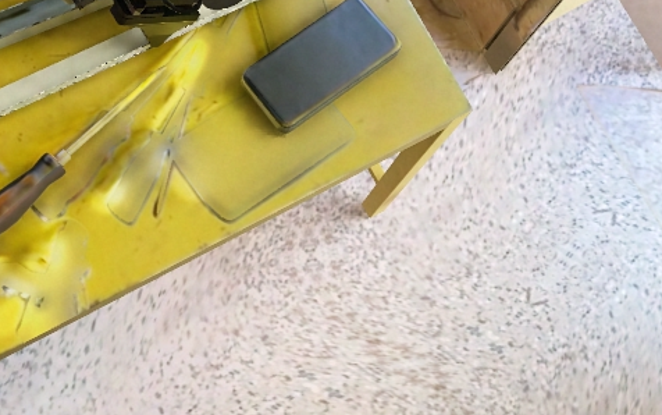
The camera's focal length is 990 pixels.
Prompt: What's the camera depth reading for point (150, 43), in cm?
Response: Approximately 111.2 cm

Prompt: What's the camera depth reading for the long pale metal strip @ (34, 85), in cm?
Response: Approximately 110.3 cm

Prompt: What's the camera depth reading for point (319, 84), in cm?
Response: Approximately 112.7 cm

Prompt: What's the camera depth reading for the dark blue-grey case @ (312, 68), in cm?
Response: Approximately 113.0 cm

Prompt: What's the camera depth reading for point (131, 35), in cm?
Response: Approximately 113.2 cm

